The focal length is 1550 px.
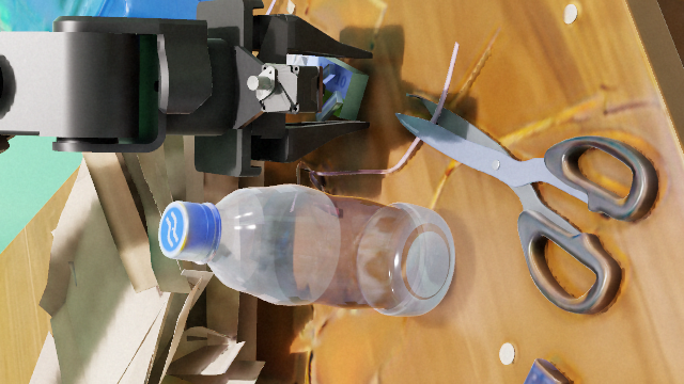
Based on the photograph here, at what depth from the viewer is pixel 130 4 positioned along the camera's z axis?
6.306 ft

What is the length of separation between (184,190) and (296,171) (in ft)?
0.42

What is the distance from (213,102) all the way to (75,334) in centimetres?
31.6

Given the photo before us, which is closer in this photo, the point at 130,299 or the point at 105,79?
the point at 105,79

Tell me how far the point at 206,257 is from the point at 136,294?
0.720 ft

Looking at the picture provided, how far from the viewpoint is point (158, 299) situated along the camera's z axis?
979 mm

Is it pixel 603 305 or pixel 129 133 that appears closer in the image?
pixel 603 305

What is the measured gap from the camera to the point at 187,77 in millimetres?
862

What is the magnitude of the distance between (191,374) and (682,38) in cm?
39.6

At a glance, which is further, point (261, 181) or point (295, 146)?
point (261, 181)

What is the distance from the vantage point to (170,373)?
1.06 meters

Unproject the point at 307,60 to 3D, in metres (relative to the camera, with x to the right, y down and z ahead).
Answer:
(-0.023, -0.086, 1.007)

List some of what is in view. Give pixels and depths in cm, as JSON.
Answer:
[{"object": "beige cardboard", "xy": [161, 367], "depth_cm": 101.4}, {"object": "black handled scissors", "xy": [488, 161], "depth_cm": 85.2}, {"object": "clear water bottle", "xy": [278, 248], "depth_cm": 80.2}, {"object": "purple plastic string", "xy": [394, 169], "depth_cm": 92.4}]

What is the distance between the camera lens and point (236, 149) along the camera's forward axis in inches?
35.03

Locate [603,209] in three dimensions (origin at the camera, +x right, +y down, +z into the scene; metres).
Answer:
(0.130, 0.009, 0.774)

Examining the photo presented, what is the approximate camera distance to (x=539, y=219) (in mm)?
810

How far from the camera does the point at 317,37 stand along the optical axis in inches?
35.85

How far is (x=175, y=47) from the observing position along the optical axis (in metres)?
0.86
